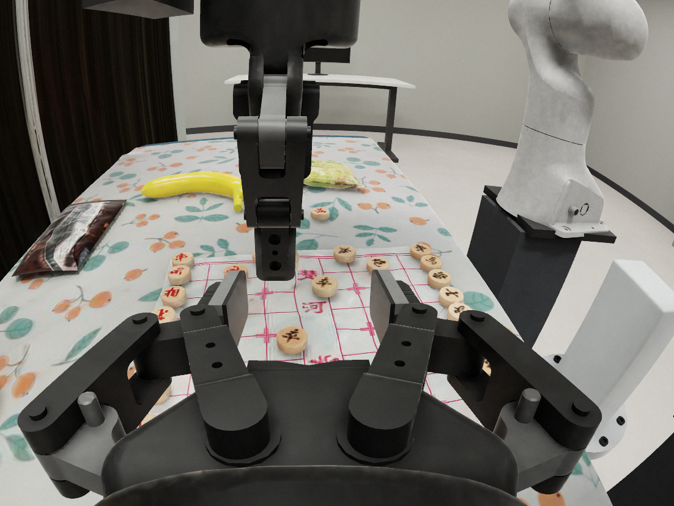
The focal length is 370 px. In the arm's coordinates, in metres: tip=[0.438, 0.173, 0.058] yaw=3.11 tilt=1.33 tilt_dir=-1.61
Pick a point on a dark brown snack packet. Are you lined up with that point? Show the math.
Dark brown snack packet: pixel (55, 244)
Spot straight below the gripper: (306, 437)
Gap right in the image ≈ -0.324 m
Gap up in the image ≈ 0.229 m
Image right, in the arm's axes = (cos(yaw), sin(yaw)) = (cos(3.11), sin(3.11)) = (-1.000, 0.032)
Image up, in the arm's axes = (-sin(yaw), cos(yaw)) = (-0.032, -1.000)
Move = gap right × image right + gap up × image up = -0.324 × (-1.000, 0.032) + 0.229 × (-0.032, -1.000) = (0.317, -0.239) m
New position = tip + move = (0.438, 0.173) + (0.317, -0.239) = (0.755, -0.066) m
Length of the move = √(0.317² + (-0.239)²) = 0.397 m
Lined up (within 0.02 m)? 0.397 ≥ 0.02, so no
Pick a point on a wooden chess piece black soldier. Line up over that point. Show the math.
Wooden chess piece black soldier: pixel (289, 334)
Spot straight below the gripper: (306, 437)
Gap right in the image ≈ -0.013 m
Gap up in the image ≈ 0.087 m
Image right, in the arm's axes = (cos(yaw), sin(yaw)) = (cos(3.11), sin(3.11)) = (-1.000, 0.032)
Image up, in the arm's axes = (-sin(yaw), cos(yaw)) = (-0.032, -1.000)
Move = gap right × image right + gap up × image up = -0.013 × (-1.000, 0.032) + 0.087 × (-0.032, -1.000) = (0.010, -0.087) m
New position = tip + move = (0.438, 0.173) + (0.010, -0.087) = (0.448, 0.086) m
Length of the move = √(0.010² + (-0.087)²) = 0.088 m
Lined up already (within 0.02 m)? 0.088 ≥ 0.02, so no
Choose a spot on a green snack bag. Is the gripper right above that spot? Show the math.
Green snack bag: pixel (323, 174)
Spot straight below the gripper: (306, 437)
Gap right in the image ≈ 0.025 m
Gap up in the image ≈ 0.433 m
Image right, in the arm's axes = (cos(yaw), sin(yaw)) = (cos(3.11), sin(3.11)) = (-1.000, 0.032)
Image up, in the arm's axes = (-sin(yaw), cos(yaw)) = (-0.032, -1.000)
Move = gap right × image right + gap up × image up = 0.025 × (-1.000, 0.032) + 0.433 × (-0.032, -1.000) = (-0.039, -0.432) m
New position = tip + move = (0.438, 0.173) + (-0.039, -0.432) = (0.399, -0.259) m
Length of the move = √((-0.039)² + (-0.432)²) = 0.434 m
Lined up (within 0.02 m)? 0.434 ≥ 0.02, so no
